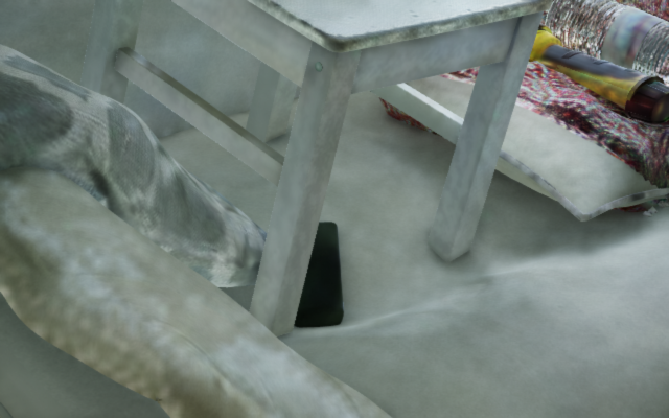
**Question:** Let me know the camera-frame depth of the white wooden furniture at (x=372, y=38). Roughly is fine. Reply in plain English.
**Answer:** 1.5 metres, roughly.

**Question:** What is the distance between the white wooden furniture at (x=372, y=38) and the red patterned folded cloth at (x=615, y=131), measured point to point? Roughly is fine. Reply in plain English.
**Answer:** roughly 0.4 metres

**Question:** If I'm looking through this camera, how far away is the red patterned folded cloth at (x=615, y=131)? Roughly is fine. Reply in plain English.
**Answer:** Roughly 1.8 metres.

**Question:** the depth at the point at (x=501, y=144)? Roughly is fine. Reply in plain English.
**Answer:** 1.7 metres or so.

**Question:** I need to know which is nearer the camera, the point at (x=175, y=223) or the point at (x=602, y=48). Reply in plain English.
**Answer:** The point at (x=175, y=223) is closer.

